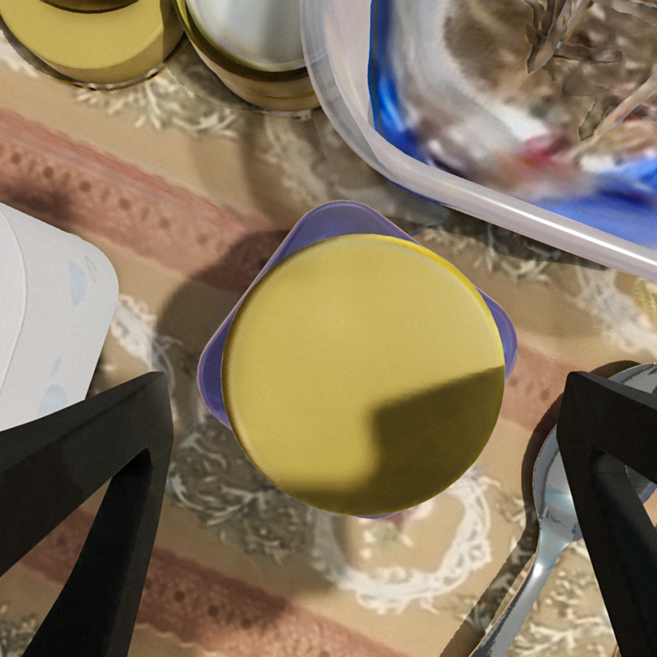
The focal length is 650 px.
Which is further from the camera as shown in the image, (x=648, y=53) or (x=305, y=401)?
(x=648, y=53)

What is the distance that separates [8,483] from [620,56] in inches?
7.15

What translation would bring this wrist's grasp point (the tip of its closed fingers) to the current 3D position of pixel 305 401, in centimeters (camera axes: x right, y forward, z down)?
(-1.1, 1.3, 0.1)

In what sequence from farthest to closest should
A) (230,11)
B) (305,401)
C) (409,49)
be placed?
1. (230,11)
2. (409,49)
3. (305,401)

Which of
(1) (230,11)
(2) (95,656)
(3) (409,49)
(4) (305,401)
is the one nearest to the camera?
(2) (95,656)

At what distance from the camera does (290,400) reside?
12.9cm

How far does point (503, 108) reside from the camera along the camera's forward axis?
6.78 inches

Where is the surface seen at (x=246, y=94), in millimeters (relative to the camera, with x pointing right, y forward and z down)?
(-25, 200, -72)

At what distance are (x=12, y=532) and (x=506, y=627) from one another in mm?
185

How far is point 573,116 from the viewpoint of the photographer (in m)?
0.180

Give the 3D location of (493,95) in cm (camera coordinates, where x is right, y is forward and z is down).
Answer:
(4.3, 16.9, -6.1)

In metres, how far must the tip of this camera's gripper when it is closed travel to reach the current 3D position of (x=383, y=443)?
0.017

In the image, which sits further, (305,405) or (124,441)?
(305,405)

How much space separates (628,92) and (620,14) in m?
0.020

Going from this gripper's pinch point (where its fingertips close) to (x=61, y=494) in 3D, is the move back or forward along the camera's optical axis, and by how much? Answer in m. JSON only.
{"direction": "back", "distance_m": 0.044}

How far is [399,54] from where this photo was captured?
0.530 ft

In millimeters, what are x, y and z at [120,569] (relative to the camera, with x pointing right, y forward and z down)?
(-30, 94, 35)

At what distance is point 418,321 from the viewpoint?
128mm

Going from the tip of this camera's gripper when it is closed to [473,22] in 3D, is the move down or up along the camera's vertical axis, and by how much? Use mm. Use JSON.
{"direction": "up", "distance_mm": 86}

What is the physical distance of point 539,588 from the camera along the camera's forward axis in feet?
0.679

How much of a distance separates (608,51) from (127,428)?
0.161m

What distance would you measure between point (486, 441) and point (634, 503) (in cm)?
3.4

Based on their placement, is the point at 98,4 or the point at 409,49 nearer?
the point at 409,49

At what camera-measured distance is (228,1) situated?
0.603ft

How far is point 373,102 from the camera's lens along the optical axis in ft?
0.561

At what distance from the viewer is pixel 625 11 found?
148 millimetres

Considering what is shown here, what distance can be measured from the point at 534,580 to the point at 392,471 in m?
0.106
